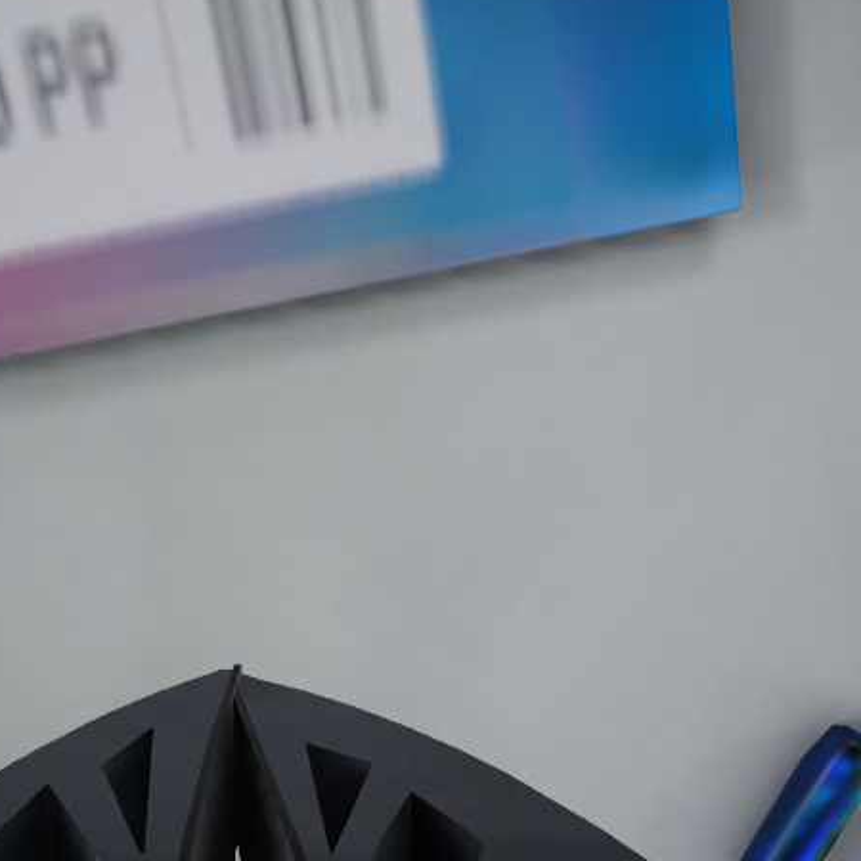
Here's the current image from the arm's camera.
Input: Alignment to the point at (127, 247), two components please: lateral and vertical. (Unit: centimetres)
Output: left by 1.1 and up by 3.6
Input: What is the forward (approach-axis) distance from the jaw tips to the point at (127, 247) (centimetres)? Number only.
Output: 6.3
